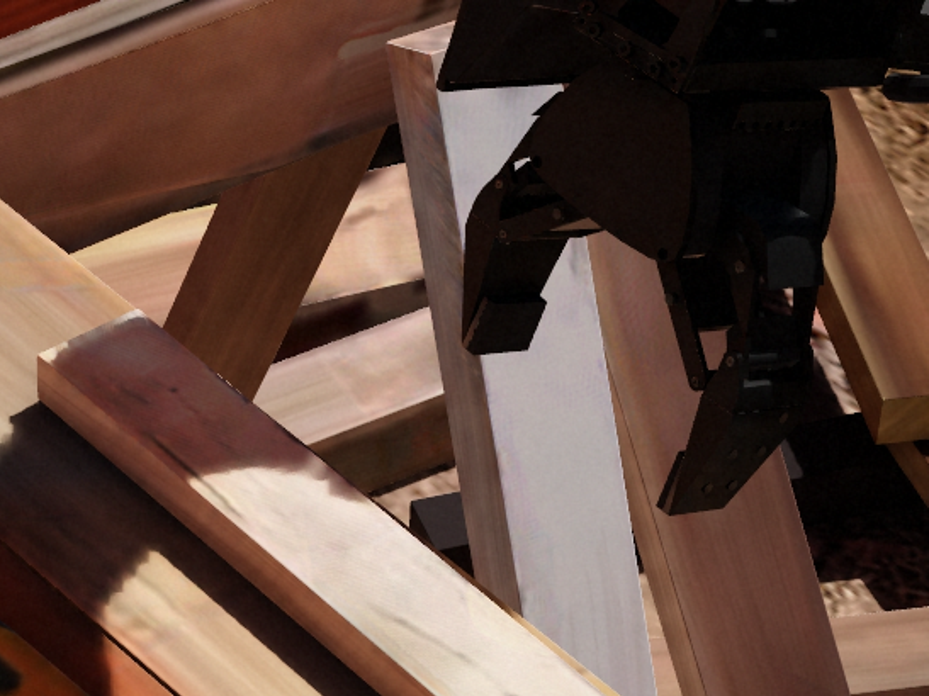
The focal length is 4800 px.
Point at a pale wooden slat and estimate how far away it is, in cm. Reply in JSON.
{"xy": [284, 538], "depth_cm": 171.4}
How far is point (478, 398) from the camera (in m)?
2.10
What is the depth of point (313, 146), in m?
2.18
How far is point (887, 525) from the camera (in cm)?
278.9
